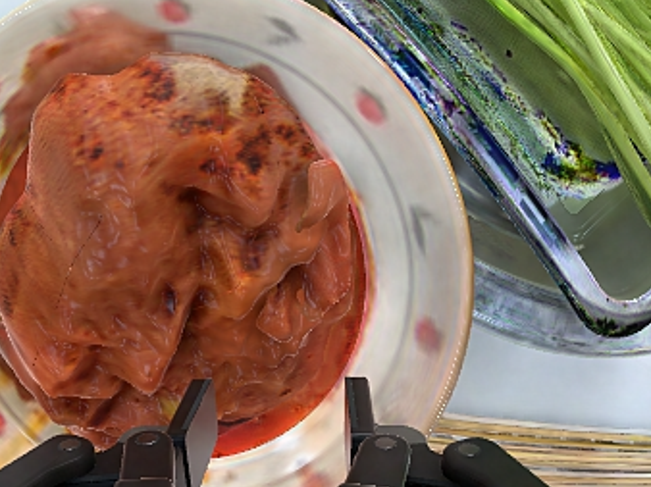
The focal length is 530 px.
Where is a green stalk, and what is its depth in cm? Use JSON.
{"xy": [571, 2], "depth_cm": 14.7}
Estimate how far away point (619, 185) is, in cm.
23.6
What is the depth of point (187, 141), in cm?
16.8
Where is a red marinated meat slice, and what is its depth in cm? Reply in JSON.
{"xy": [324, 285], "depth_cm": 18.9}
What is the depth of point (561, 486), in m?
0.225
